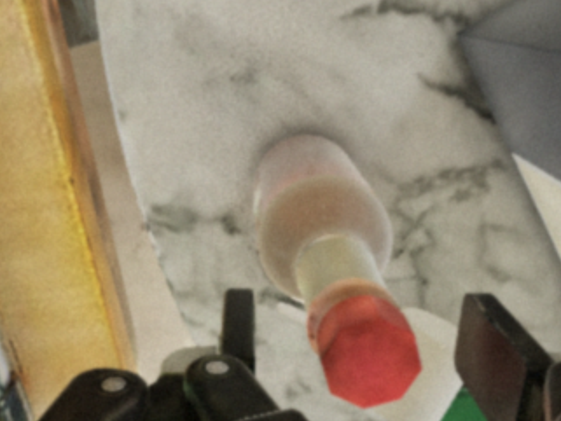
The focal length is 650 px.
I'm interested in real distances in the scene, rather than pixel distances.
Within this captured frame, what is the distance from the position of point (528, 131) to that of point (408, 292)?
10.8 cm

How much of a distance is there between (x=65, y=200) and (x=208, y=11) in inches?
5.11

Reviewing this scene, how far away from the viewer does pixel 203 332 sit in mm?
349

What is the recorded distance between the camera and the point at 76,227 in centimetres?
35.8

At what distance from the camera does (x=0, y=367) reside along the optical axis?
1.200 ft

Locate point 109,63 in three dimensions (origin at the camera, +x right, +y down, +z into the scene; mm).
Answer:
(-80, -68, 306)

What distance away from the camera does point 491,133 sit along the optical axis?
0.327 metres

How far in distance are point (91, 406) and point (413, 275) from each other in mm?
262

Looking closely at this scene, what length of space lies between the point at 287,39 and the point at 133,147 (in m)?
0.089

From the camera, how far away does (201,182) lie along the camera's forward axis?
325 millimetres

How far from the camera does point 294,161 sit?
26.8 centimetres

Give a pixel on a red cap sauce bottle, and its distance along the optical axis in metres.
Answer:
[320,252], 0.202 metres

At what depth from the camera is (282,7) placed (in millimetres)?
304

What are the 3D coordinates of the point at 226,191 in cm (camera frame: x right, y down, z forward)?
(-2.8, -0.9, 32.7)

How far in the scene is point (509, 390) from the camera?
5.42 inches
